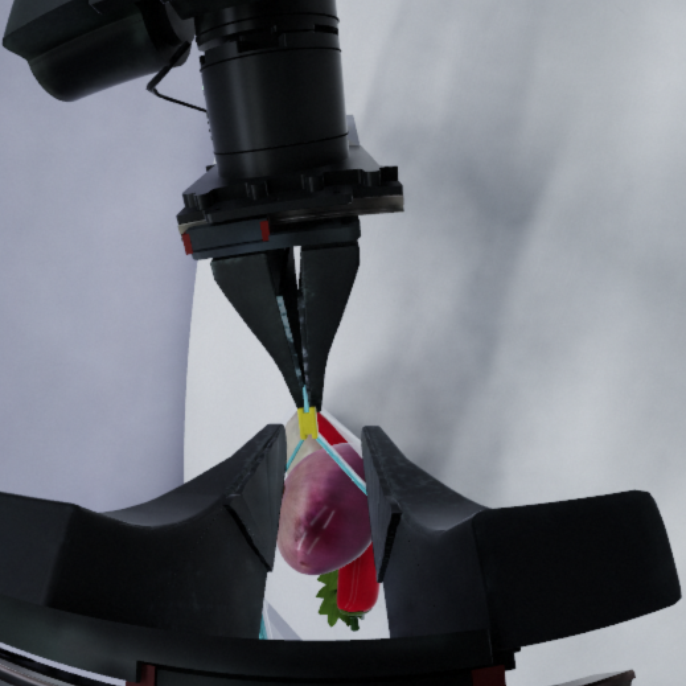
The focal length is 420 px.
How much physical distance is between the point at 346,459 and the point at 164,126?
43.5 centimetres

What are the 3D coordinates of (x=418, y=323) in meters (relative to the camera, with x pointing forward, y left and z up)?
(0.304, -0.055, 0.015)

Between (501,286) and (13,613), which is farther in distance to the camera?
(501,286)

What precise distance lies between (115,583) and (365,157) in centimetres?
16.5

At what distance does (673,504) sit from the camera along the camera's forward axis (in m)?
0.181

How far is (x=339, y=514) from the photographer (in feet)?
0.677

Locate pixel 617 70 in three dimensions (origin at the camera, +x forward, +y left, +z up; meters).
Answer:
(0.174, -0.160, 0.168)

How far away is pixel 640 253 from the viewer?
0.621ft

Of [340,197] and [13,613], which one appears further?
[340,197]

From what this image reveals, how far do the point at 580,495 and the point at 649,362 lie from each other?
0.096 meters

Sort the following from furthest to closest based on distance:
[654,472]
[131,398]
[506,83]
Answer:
[131,398]
[506,83]
[654,472]

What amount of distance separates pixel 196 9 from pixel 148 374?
54.5cm

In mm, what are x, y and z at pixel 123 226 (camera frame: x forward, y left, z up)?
(446, 263, 147)

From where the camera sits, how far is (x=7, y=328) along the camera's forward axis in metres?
0.381

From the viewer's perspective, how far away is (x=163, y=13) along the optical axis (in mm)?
115

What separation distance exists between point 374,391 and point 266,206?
23.3 centimetres

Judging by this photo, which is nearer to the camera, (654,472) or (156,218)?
(654,472)

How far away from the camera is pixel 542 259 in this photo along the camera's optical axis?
0.763 feet

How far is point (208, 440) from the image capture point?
0.582 metres

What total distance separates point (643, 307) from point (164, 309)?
0.538 metres

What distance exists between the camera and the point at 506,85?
0.226m

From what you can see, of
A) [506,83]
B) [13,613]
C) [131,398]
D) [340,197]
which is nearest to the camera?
[13,613]

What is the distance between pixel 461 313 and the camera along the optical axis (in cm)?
27.8
